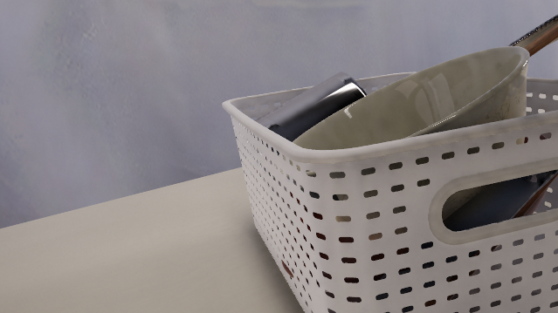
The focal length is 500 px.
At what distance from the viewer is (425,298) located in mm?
180

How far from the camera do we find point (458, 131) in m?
0.161

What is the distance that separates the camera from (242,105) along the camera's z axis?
0.355m

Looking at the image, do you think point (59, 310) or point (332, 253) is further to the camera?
point (59, 310)

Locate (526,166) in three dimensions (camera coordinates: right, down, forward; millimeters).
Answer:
(87, 3, 174)

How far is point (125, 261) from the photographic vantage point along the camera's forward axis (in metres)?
0.329

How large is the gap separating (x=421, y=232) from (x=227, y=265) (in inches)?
6.22

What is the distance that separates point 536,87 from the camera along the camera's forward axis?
253mm

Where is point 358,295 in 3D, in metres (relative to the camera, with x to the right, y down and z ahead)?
(0.028, 0.049, 0.175)

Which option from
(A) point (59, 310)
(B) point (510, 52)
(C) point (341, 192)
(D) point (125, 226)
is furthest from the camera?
(D) point (125, 226)

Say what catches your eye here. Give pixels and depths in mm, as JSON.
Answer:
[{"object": "white basket", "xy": [557, 291], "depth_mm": 195}]

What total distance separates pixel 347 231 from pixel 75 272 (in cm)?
22.4

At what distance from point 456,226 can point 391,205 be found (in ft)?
0.144

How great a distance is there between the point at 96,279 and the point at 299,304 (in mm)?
136

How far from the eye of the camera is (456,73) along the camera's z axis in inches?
10.51

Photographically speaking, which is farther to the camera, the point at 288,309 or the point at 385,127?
the point at 385,127

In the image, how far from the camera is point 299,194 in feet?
0.605

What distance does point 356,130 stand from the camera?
0.956ft
